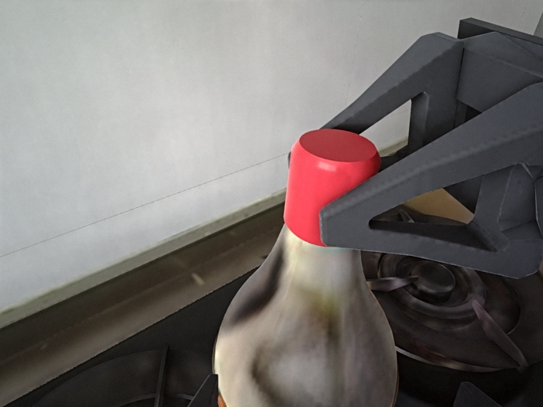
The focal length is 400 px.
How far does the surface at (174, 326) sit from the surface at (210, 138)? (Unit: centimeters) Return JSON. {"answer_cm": 22.4}
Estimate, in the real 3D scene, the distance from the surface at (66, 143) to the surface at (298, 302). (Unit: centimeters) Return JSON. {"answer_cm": 31.7}
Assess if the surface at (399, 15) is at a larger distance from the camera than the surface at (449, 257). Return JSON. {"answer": true}
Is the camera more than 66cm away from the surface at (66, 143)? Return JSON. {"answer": false}
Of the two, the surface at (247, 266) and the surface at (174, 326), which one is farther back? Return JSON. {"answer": "surface at (247, 266)"}
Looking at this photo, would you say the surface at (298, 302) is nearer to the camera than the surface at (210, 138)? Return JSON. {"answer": true}
